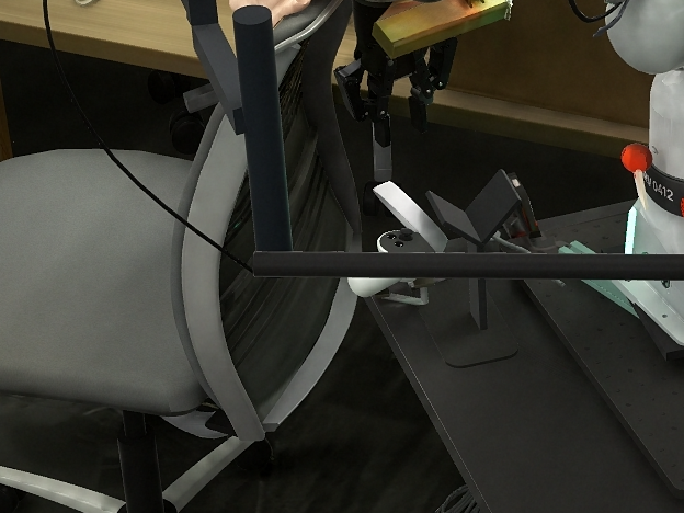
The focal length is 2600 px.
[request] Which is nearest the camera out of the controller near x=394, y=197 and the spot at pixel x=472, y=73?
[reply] The controller near x=394, y=197
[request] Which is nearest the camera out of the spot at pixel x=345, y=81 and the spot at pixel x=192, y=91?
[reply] The spot at pixel x=345, y=81
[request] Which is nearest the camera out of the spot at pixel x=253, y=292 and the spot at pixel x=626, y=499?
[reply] The spot at pixel x=626, y=499
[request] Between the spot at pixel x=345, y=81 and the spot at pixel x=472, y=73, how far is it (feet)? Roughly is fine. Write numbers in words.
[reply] Two feet
